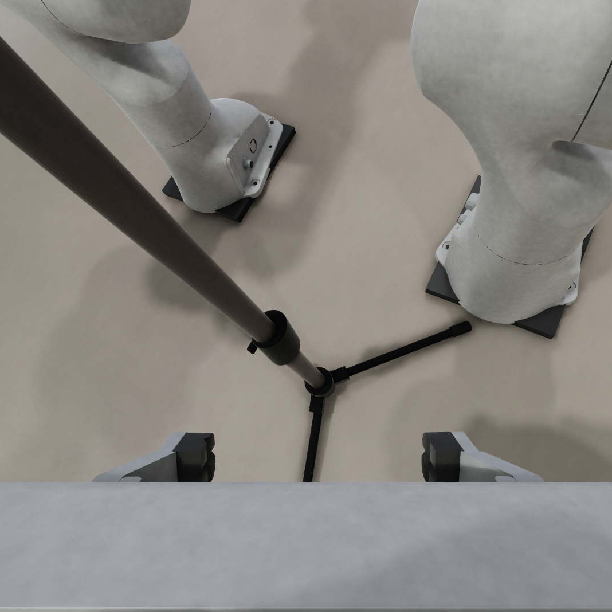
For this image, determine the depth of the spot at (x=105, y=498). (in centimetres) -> 9.6 centimetres
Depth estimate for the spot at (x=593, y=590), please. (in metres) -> 0.068 metres
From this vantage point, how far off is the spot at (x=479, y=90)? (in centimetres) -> 25.9 centimetres
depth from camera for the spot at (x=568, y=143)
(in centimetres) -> 32.3 centimetres
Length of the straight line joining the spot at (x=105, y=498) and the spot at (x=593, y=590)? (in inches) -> 3.9 inches
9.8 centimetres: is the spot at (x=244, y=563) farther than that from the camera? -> No
